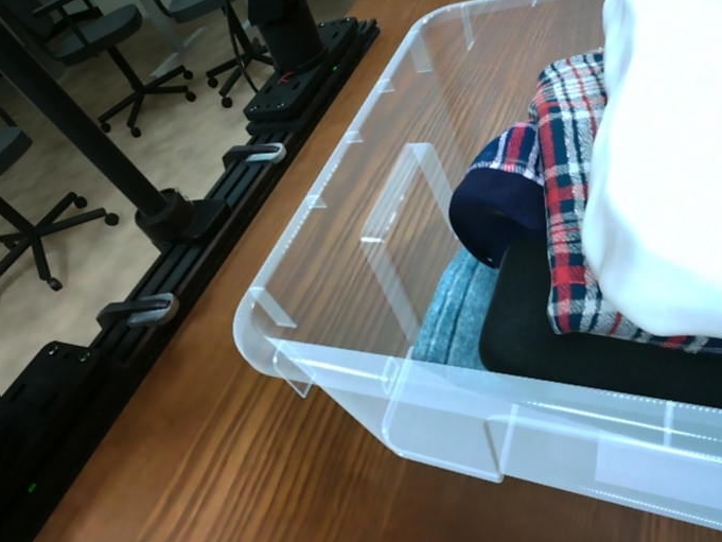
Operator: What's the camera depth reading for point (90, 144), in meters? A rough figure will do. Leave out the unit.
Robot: 0.41
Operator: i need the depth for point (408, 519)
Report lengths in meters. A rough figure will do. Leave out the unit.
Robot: 0.26
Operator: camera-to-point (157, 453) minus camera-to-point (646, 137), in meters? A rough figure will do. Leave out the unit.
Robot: 0.17
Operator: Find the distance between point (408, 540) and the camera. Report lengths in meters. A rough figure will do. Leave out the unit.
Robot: 0.25
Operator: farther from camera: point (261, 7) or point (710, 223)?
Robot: point (261, 7)
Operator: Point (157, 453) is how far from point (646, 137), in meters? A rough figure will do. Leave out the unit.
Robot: 0.34
